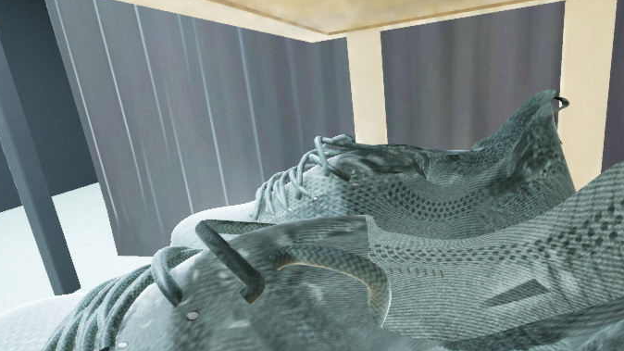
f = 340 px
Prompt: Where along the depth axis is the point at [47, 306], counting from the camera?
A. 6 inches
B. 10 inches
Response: A

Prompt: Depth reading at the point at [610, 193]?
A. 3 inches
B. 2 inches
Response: A

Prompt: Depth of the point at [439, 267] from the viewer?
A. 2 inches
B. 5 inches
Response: B

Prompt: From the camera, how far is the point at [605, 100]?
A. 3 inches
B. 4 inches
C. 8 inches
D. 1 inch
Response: C

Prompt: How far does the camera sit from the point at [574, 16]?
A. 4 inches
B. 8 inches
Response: B

